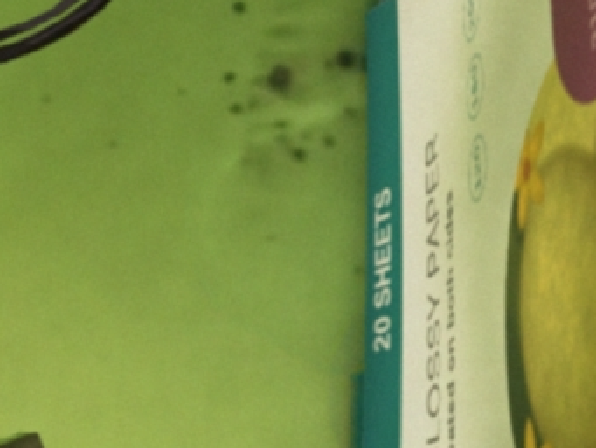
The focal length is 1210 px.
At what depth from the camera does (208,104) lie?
1.537 ft

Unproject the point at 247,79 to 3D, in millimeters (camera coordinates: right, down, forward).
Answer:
(-20, -56, 473)

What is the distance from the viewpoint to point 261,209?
1.511 ft

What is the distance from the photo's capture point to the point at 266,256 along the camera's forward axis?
1.496 feet

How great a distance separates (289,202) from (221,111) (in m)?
0.044

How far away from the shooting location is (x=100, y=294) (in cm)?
44.4

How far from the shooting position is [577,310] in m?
0.270

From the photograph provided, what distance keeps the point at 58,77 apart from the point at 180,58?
0.046 metres

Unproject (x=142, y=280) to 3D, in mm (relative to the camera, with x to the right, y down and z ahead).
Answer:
(-56, 20, 447)

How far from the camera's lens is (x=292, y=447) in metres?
0.439

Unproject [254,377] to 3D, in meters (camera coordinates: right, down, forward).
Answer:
(-0.015, 0.055, 0.444)

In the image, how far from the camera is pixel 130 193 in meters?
0.455

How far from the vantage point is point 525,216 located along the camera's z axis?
312 mm

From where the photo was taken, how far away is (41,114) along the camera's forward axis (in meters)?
0.459

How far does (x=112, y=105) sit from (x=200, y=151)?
0.037m

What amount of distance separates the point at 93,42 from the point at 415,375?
0.177 meters
